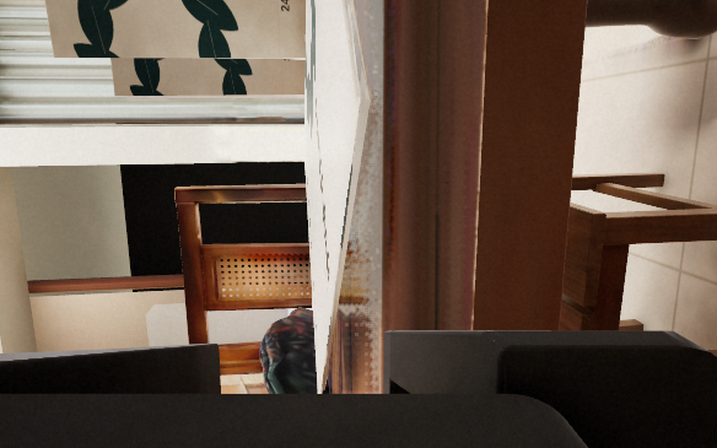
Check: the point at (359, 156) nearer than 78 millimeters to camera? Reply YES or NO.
NO
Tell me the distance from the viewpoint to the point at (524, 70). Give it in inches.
~10.8 inches
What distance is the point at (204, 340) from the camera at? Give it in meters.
~1.061 meters
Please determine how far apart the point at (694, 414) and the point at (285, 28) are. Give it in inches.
~22.5 inches
